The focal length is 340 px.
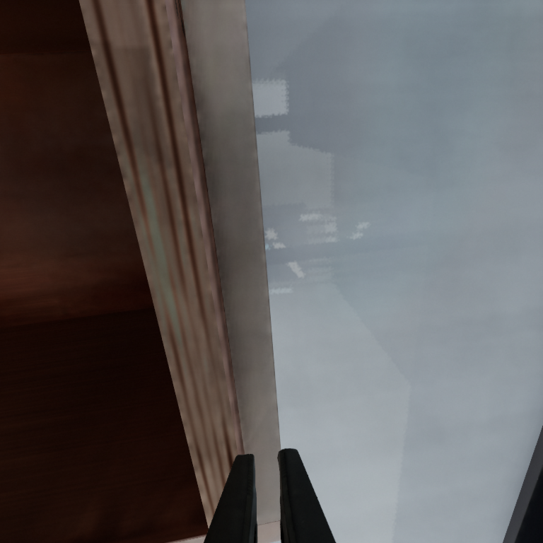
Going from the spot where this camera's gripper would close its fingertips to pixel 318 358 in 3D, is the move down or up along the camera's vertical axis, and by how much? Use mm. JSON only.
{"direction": "down", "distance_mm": 81}

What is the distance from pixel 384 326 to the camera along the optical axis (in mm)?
527

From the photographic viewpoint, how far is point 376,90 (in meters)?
0.39

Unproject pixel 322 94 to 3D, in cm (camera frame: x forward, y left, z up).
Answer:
(38.5, -5.8, 20.0)

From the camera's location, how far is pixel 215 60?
0.342 feet

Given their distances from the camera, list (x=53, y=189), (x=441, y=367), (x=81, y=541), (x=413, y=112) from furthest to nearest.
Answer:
(x=441, y=367)
(x=413, y=112)
(x=53, y=189)
(x=81, y=541)

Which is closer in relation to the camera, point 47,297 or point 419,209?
point 47,297

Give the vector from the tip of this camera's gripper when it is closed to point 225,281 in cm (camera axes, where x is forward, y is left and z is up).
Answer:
(3.9, 1.7, 5.0)

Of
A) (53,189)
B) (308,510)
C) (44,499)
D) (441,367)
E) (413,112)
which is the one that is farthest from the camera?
(441,367)

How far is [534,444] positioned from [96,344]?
0.85m

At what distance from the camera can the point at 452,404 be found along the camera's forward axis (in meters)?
0.62

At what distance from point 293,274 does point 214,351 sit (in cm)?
36.7

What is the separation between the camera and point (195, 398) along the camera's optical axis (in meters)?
0.11

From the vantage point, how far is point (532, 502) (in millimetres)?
749

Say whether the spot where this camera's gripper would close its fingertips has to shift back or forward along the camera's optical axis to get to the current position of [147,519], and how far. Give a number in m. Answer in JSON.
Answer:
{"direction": "forward", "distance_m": 0.109}

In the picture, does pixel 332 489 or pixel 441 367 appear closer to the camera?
pixel 441 367

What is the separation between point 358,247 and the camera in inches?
18.38

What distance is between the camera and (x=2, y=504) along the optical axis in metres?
0.22

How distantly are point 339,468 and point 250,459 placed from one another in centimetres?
65.3

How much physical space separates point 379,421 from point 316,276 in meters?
0.32

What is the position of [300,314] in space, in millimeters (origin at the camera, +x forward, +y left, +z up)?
(495, -41, -63)

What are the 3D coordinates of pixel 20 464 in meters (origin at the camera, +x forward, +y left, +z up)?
(0.243, 0.179, -0.137)

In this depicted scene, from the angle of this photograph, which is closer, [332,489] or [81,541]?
[81,541]

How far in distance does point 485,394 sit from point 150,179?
72.9 centimetres

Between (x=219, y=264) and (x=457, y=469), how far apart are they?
80.7 centimetres

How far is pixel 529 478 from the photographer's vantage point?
2.415 ft

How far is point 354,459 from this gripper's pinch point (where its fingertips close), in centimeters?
63.9
